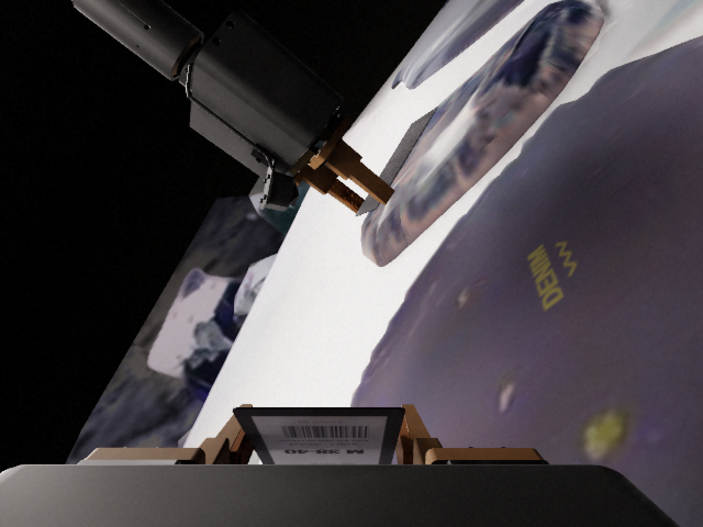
**Give me the range from the camera to point (253, 352). Answer in centimetres. Leave out the unit.**
116.8

**Quick one: the dark folded garment at pixel (467, 14) or point (437, 298), which is farther out from the camera?**
dark folded garment at pixel (467, 14)

**Where along the depth axis is point (416, 296), counting from the camera? Answer in centimetres. Leave out the unit.**
52.9

**How far is point (253, 352) to the dark folded garment at pixel (467, 14)? Answer in centimetres. Leave out the unit.**
106.0

